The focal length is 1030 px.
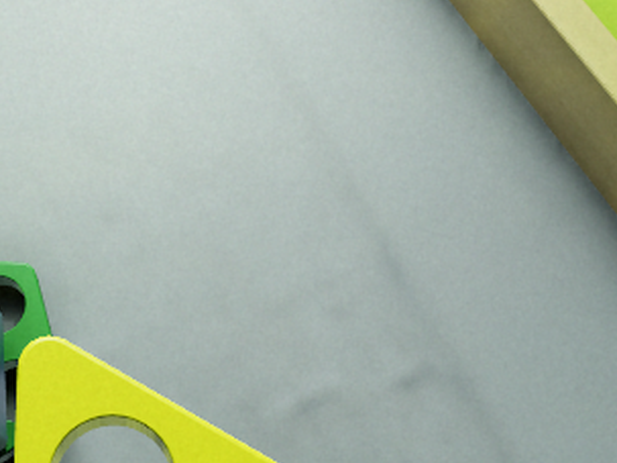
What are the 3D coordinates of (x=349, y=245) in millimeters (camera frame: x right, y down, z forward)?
(9, 3, 241)

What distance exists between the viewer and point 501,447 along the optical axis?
0.765 ft

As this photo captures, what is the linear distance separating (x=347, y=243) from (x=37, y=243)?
0.232 feet

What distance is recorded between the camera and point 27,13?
0.246 meters

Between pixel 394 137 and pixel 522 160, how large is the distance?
3.0 cm

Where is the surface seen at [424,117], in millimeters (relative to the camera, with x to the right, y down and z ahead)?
(27, -27, 254)

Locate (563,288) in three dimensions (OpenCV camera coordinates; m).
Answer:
(0.056, 0.013, 0.246)

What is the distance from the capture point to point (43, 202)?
9.17 inches

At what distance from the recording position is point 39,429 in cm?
10.3

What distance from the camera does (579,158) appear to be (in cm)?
25.2

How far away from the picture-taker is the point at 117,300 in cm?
22.9

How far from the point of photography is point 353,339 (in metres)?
0.235

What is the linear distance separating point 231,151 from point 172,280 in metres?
0.034

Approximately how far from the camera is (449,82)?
25.7 cm

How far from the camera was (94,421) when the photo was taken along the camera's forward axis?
0.105 metres

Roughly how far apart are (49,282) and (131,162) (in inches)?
1.35
